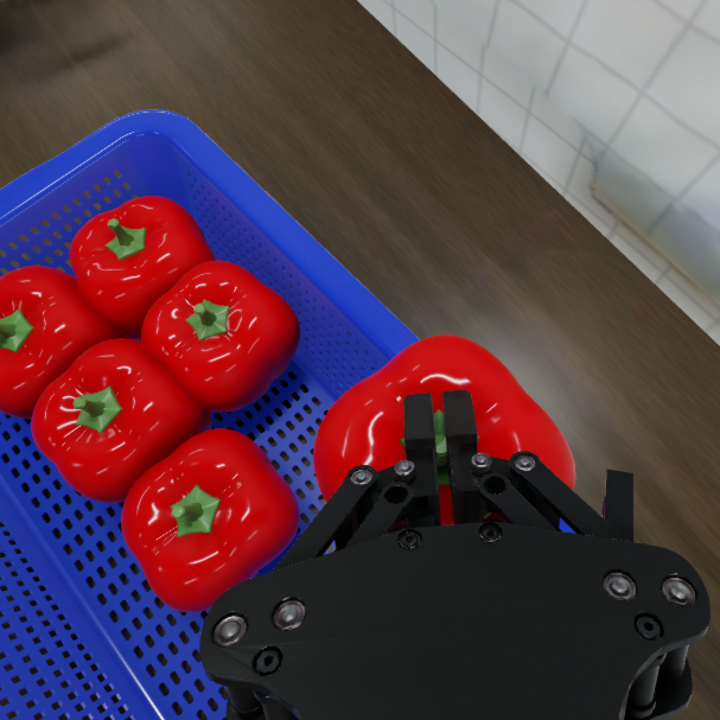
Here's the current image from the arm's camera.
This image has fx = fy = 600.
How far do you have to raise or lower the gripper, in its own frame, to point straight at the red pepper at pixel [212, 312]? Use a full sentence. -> The TCP, moving up or down in the tool frame to center on the red pepper at pixel [212, 312], needs to go 0.053 m down.
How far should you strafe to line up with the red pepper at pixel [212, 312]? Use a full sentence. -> The left/right gap between the gripper fingers and the red pepper at pixel [212, 312] measures 0.112 m left.
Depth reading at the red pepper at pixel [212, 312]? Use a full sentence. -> Along the camera's viewing axis, the red pepper at pixel [212, 312] is 0.325 m out.
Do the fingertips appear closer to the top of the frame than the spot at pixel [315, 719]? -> Yes.
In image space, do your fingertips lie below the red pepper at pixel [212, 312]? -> Yes.
